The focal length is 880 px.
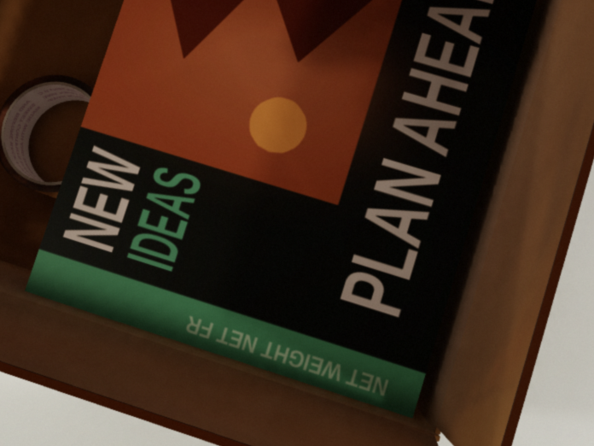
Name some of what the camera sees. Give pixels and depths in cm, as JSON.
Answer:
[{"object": "brown tape roll", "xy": [59, 87], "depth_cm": 64.3}]

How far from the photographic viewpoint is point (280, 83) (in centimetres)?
49.4

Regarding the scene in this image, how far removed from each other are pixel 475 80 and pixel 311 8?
100 mm

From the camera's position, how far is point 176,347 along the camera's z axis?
0.451 metres

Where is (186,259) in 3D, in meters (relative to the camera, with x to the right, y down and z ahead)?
(-0.061, 0.020, 0.487)

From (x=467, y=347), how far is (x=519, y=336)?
3.82 inches

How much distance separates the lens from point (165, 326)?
48.4cm

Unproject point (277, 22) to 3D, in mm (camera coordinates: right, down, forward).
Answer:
(-11, -113, 497)

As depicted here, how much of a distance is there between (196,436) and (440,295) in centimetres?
21.1

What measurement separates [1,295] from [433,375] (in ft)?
0.797

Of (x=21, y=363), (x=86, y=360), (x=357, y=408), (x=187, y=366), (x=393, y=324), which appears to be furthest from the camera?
(x=393, y=324)

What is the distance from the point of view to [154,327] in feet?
1.590

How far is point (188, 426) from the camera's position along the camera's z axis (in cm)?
30.1

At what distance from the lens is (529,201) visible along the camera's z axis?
37.6 cm

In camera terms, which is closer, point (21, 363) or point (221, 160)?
point (21, 363)

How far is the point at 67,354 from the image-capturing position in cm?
35.3

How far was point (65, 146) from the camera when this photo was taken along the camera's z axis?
680mm
